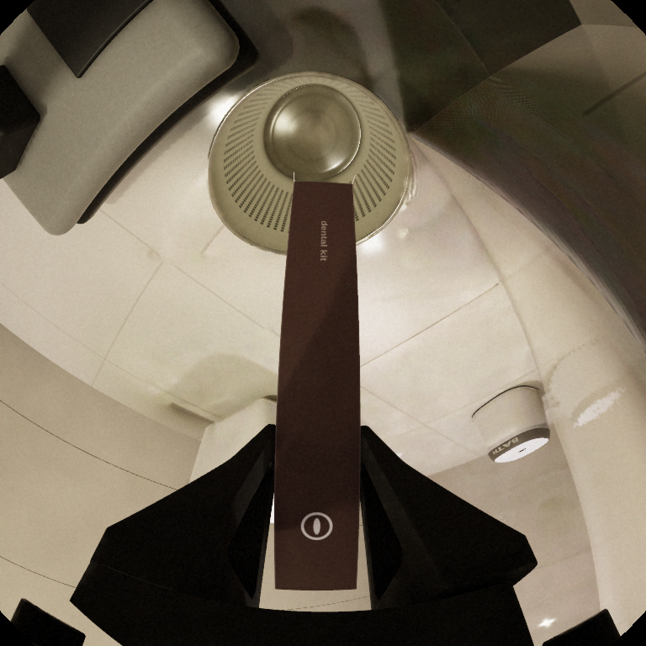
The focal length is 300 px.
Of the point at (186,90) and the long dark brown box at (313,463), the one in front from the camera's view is the long dark brown box at (313,463).
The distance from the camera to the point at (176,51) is two hundred thirteen millimetres.
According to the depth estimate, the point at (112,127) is two hundred sixty-five millimetres from the camera.
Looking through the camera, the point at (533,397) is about one thousand eighty-five millimetres away.
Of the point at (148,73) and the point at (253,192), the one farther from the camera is the point at (253,192).
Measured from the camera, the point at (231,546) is seventy-three millimetres away.
